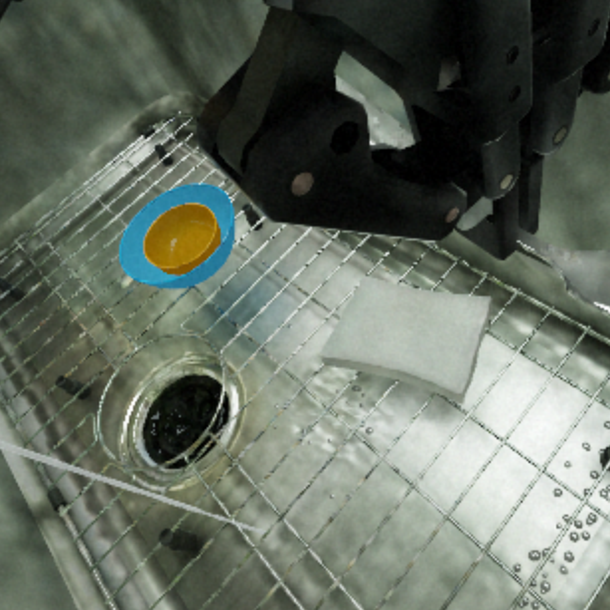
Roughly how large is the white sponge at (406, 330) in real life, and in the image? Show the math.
Physical size ≈ 10.5 cm
Edge pixels: (342, 312), (478, 351)
Apparent size = √((478 − 342)² + (351 − 312)²) = 141 px
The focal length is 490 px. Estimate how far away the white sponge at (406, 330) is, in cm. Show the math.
Distance = focal length × physical size / apparent size = 490 × 10.5 / 141 = 36.5 cm
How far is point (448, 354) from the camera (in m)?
0.34
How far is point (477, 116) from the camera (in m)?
0.10
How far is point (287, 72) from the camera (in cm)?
7.8
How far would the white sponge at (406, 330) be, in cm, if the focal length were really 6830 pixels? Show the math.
Distance = focal length × physical size / apparent size = 6830 × 10.5 / 141 = 508.6 cm
